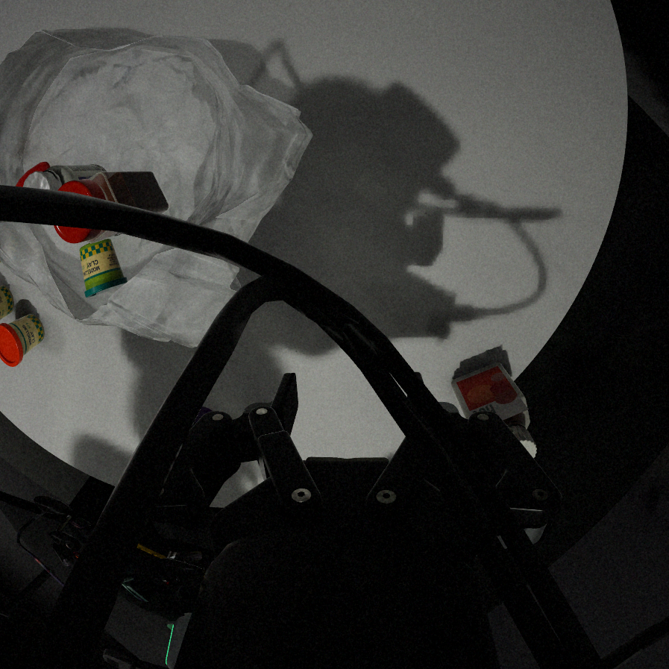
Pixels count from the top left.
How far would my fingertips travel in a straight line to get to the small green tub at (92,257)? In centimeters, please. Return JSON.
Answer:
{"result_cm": 26.3}
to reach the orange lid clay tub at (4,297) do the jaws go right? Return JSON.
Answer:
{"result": false}
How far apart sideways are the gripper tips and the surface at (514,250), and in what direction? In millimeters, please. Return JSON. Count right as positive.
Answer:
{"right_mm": 144}
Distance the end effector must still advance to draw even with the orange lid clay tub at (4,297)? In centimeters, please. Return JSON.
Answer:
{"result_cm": 11.7}
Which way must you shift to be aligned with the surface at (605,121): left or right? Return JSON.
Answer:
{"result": "right"}
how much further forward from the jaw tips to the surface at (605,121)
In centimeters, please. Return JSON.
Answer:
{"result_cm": 14.1}
